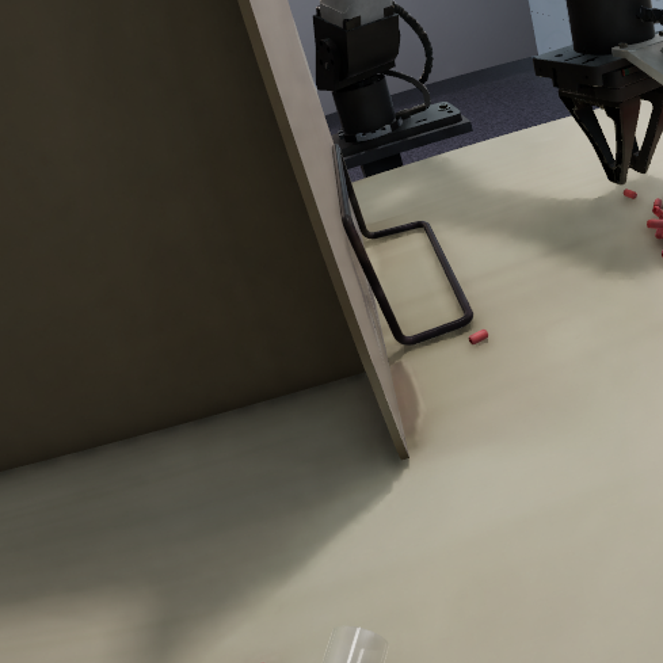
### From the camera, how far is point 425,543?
25.0 cm

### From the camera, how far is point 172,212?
29.9 cm

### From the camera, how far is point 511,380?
31.2 cm

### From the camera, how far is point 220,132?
27.9 cm

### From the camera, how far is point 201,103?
27.1 cm

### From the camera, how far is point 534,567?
22.2 cm

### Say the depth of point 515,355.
32.6 cm

